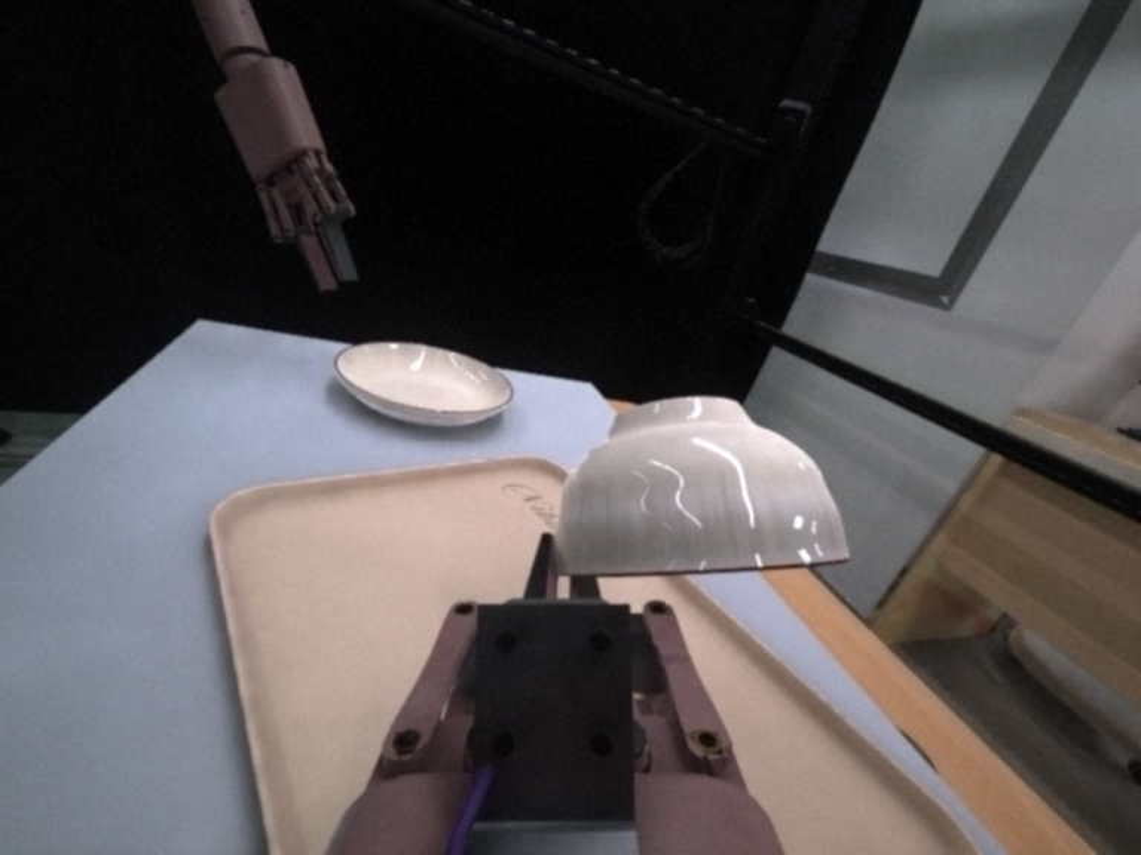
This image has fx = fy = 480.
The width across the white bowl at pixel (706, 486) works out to 9.4 cm.
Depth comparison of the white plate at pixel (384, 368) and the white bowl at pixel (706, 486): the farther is the white plate.
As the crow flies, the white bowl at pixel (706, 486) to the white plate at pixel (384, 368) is 47.7 cm.
